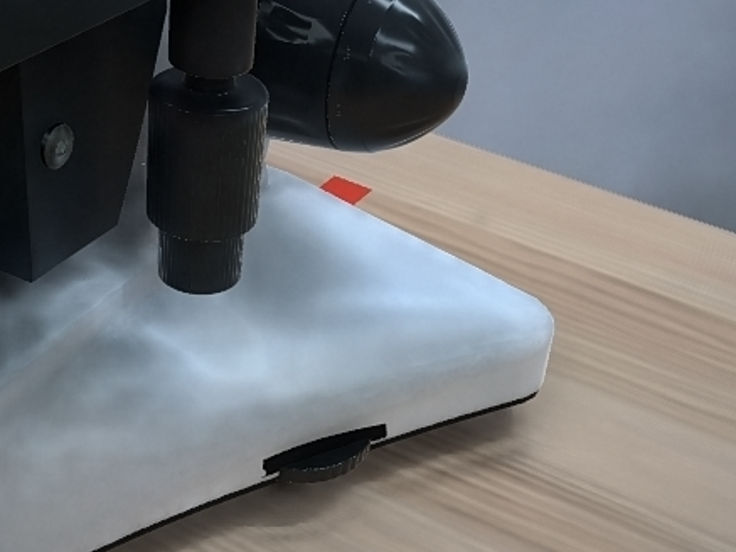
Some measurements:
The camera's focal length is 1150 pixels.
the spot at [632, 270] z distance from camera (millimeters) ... 488
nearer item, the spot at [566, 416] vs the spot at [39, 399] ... spot at [39, 399]
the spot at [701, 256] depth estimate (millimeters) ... 505
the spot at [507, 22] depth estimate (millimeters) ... 1313
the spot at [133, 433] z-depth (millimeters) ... 304
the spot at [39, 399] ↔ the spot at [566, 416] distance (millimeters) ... 189
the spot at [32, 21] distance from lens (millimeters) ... 182
